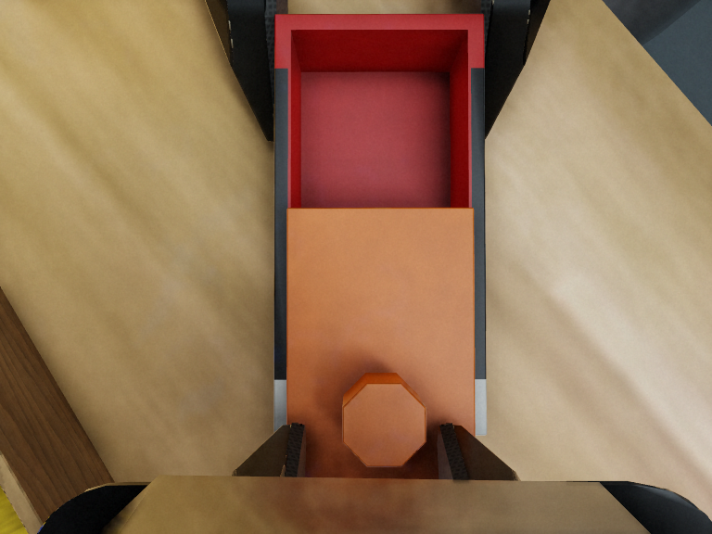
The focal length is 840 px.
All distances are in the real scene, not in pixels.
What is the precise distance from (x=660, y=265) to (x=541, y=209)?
29 mm

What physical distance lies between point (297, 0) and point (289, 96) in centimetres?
4.4

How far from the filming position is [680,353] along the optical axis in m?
0.18

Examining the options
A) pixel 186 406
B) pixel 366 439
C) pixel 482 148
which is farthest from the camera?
pixel 186 406

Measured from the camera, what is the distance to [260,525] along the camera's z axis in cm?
3.8

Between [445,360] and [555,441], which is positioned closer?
[445,360]

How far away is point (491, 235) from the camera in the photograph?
18.4 cm

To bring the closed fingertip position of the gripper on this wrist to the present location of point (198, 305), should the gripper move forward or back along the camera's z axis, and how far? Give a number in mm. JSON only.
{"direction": "forward", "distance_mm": 37}

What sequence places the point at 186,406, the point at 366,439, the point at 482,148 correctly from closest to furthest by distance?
the point at 366,439 → the point at 482,148 → the point at 186,406

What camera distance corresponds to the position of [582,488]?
0.04 m

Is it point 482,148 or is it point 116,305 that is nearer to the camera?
point 482,148

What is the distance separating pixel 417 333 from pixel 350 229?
2.2 centimetres

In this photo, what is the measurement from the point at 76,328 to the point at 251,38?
0.243 feet

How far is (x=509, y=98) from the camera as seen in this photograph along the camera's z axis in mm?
185

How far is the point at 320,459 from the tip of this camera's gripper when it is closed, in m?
0.01

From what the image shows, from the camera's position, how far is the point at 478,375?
0.492ft

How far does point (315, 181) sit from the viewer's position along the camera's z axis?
18.0 centimetres

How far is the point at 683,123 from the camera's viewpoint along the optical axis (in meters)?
0.18

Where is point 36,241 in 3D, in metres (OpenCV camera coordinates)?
(-0.069, -0.006, 0.183)

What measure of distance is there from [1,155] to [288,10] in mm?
70

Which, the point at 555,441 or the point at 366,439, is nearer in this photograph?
the point at 366,439

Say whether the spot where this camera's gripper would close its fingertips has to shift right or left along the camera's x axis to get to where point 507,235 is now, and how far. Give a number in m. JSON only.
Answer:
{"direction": "right", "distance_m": 0.030}

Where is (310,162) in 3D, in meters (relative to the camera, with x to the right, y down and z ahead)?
(-0.010, -0.022, 0.180)

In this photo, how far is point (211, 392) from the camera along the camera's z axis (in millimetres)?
182

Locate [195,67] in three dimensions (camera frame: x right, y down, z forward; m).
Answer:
(-0.035, -0.044, 0.184)

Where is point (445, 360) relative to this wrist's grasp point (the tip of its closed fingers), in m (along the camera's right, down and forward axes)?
(0.013, -0.012, 0.002)

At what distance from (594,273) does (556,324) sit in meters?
0.01
